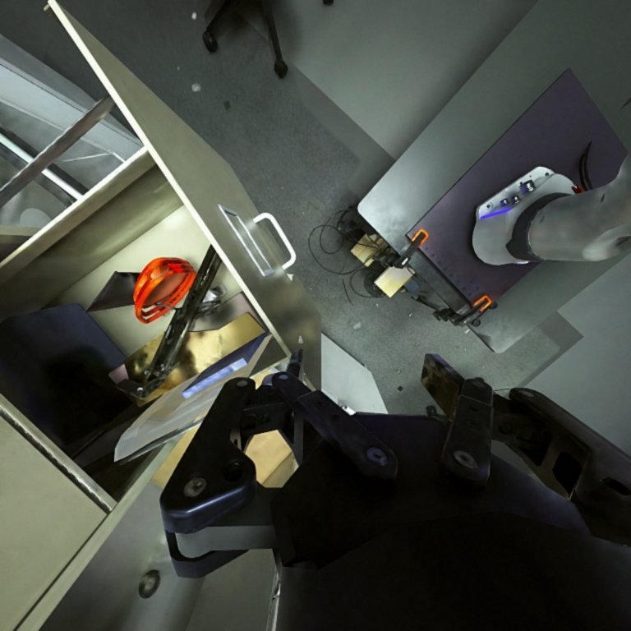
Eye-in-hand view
The 3D distance between the point at column 419, row 222 and the black tripod at column 186, row 315 comes to 56.8 centimeters.
Checking the black pouch at column 108, row 298 against the chair at column 206, row 37, the one with less depth is the black pouch.
The scene depth at the black tripod at column 186, row 315 is 37.9 centimeters.
In camera coordinates, the point at column 399, row 339 has a depth of 160.5 centimeters.
By my estimate, the point at column 28, row 407 is 43.8 centimeters from the camera.
The range offset of the point at column 231, row 80 beyond the point at column 555, row 158 is 70.0 centimeters.
